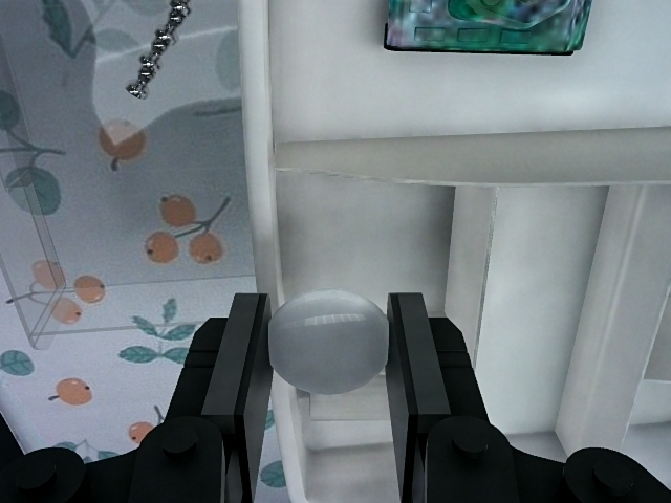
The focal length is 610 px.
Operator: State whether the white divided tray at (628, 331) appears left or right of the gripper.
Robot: Right
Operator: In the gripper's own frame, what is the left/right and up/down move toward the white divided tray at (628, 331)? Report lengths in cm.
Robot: 8.4 cm to the right / 2.6 cm down
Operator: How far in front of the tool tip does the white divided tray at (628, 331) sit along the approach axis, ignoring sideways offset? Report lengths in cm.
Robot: Approx. 3.9 cm
